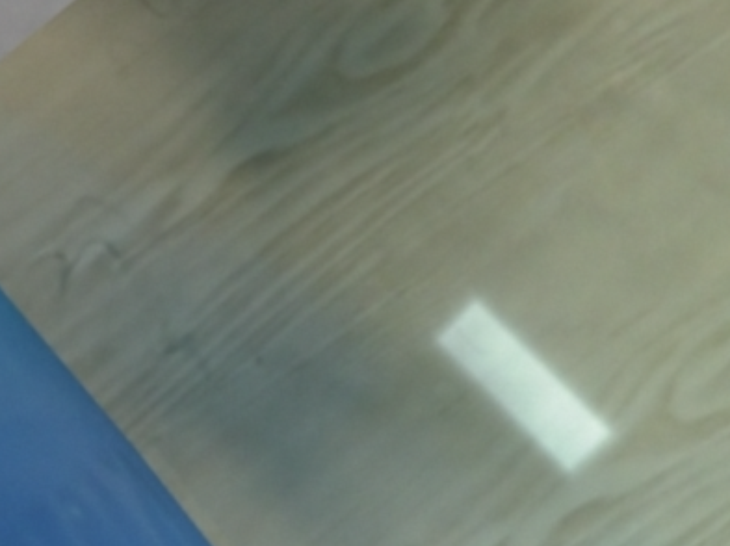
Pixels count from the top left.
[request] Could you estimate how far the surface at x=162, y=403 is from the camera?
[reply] It's 27.8 centimetres away.
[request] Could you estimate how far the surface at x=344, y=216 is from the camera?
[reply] It's 28.0 centimetres away.
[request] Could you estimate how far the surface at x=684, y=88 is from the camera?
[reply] It's 26.8 centimetres away.
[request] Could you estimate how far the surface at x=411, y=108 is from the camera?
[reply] It's 28.3 centimetres away.
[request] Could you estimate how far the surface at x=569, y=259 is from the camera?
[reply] It's 26.4 centimetres away.
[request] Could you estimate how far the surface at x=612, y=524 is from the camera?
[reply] It's 24.5 centimetres away.
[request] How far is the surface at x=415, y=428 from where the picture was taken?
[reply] The surface at x=415, y=428 sits about 26.2 centimetres away.
